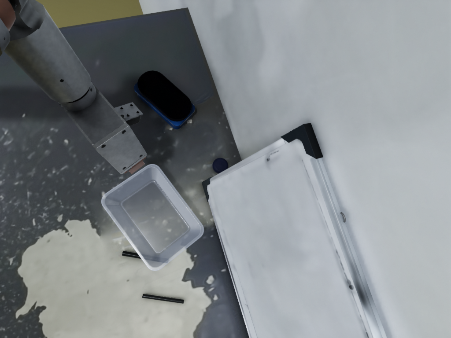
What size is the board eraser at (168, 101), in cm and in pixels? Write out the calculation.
Physical size ~ 12.4 cm
Edges: (140, 76), (188, 119)
Apparent size = sqrt((188 - 140)**2 + (119 - 76)**2) = 64 px
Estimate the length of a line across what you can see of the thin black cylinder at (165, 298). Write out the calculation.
Physical size ~ 7.7 cm
Edges: (142, 295), (184, 301)
Apparent size = sqrt((184 - 142)**2 + (301 - 295)**2) = 42 px
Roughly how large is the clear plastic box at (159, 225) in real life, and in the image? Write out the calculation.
Physical size ~ 16.3 cm
Edges: (125, 180), (180, 253)
Apparent size = sqrt((180 - 125)**2 + (253 - 180)**2) = 91 px
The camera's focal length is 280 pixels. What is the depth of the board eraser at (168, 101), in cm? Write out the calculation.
Depth = focal length * physical size / apparent size = 280 * 12.4 / 64 = 54.2 cm
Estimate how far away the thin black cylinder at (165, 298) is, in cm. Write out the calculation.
Depth = focal length * physical size / apparent size = 280 * 7.7 / 42 = 51.3 cm
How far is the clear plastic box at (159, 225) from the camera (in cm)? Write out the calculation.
Depth = focal length * physical size / apparent size = 280 * 16.3 / 91 = 50.2 cm
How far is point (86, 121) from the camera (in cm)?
30.8
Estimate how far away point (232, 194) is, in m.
0.478
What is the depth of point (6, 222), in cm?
49.5
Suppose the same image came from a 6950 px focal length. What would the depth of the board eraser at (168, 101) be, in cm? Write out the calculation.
Depth = focal length * physical size / apparent size = 6950 * 12.4 / 64 = 1346.6 cm
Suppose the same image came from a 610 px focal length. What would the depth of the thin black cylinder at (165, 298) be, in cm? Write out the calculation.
Depth = focal length * physical size / apparent size = 610 * 7.7 / 42 = 111.8 cm
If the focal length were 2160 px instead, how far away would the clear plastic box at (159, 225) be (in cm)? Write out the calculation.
Depth = focal length * physical size / apparent size = 2160 * 16.3 / 91 = 386.9 cm
